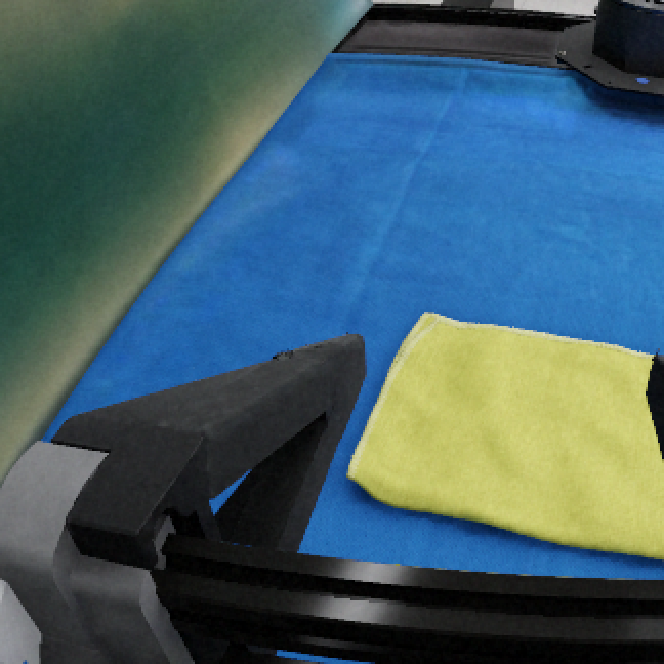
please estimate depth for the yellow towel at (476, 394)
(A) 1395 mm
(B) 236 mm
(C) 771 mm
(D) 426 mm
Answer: (D)
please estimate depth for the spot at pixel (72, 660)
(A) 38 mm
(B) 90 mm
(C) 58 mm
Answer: (B)
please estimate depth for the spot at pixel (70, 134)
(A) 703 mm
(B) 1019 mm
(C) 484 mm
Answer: (C)
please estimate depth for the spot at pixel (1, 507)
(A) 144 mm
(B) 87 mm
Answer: (B)
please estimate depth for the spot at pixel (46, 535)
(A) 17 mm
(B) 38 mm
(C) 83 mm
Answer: (C)
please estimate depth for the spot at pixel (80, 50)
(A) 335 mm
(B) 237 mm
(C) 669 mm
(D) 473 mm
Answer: (D)
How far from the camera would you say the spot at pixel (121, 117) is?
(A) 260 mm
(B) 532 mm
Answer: (B)
